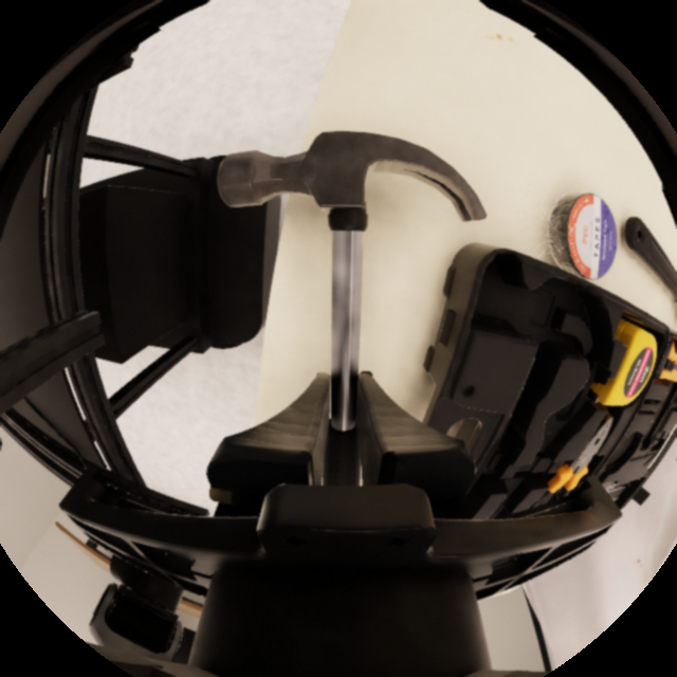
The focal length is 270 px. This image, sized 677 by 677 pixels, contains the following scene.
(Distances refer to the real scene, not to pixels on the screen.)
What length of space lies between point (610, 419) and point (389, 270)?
0.218 meters

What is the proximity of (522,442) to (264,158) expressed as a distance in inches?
8.23

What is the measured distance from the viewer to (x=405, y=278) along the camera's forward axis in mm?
135

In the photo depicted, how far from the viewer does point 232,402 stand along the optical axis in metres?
1.090

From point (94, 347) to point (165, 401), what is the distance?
3.885ft

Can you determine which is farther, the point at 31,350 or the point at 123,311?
the point at 123,311

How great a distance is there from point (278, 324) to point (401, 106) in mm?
136

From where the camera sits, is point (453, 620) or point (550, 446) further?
point (550, 446)

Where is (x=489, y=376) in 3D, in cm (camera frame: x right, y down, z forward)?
(7.3, 1.8, 11.8)

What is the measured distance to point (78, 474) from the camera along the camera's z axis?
24.6 centimetres

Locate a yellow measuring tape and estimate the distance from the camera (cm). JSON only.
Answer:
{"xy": [645, 359], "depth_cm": 10.9}

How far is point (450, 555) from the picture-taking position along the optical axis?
2.8cm

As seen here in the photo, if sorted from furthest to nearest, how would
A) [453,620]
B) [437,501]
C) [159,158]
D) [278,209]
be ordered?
[278,209] → [159,158] → [437,501] → [453,620]

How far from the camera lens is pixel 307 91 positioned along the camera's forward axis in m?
0.637

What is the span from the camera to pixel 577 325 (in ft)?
0.397

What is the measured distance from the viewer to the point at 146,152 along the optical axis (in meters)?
0.345

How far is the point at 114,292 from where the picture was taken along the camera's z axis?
0.389 metres

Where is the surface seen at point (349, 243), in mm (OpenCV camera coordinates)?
(4, -33, 90)
